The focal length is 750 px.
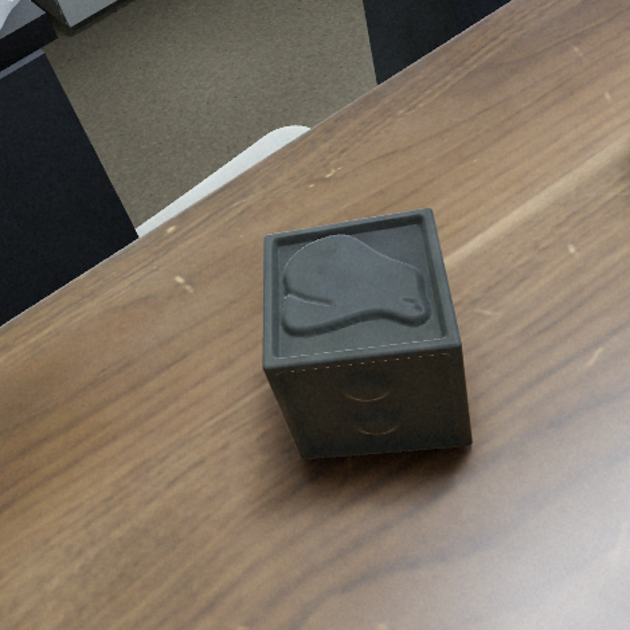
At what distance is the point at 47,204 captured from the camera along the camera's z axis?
549mm

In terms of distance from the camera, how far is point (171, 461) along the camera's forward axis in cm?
26.2

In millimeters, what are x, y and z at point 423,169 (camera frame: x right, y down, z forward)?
(44, -63, 329)

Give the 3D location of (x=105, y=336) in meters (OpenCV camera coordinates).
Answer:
(-0.088, 0.009, 0.303)

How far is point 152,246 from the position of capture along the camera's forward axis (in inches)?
13.07

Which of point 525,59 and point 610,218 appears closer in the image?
point 610,218

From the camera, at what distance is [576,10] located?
37.8 cm

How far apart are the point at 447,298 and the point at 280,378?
0.169ft

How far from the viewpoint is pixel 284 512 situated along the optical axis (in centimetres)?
24.4

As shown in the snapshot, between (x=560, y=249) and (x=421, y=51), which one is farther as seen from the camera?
(x=421, y=51)

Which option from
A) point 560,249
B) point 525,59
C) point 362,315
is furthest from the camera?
point 525,59

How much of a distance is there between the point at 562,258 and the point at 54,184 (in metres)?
0.392

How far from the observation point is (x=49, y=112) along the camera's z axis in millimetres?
506

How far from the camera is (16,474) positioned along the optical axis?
0.269 metres

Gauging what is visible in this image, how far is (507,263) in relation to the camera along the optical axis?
0.949 ft

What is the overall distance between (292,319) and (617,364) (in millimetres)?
106

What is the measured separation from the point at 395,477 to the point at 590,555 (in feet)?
0.179

